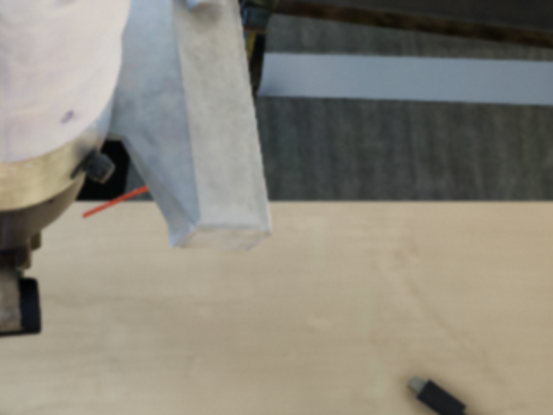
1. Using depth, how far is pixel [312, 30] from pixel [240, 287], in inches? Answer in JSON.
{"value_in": 37.5}
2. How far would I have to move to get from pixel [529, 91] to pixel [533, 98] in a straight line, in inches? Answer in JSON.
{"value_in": 0.4}
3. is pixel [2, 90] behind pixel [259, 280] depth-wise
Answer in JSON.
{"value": false}
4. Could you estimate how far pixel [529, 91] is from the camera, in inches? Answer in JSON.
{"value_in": 66.9}
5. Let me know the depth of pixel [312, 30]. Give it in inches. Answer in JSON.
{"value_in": 66.3}
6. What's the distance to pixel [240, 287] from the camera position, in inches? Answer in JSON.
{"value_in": 30.1}
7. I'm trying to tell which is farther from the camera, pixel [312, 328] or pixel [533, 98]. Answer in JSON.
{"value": "pixel [533, 98]"}
